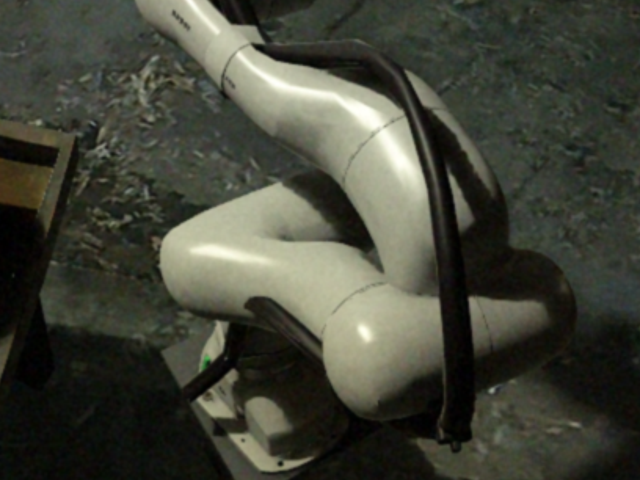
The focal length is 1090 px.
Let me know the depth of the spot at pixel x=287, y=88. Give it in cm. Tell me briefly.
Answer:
About 88.8 cm.
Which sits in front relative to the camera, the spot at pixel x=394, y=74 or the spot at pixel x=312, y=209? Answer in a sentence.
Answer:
That would be the spot at pixel x=394, y=74.
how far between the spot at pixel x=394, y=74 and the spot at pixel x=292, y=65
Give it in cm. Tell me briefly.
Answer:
12.5 cm
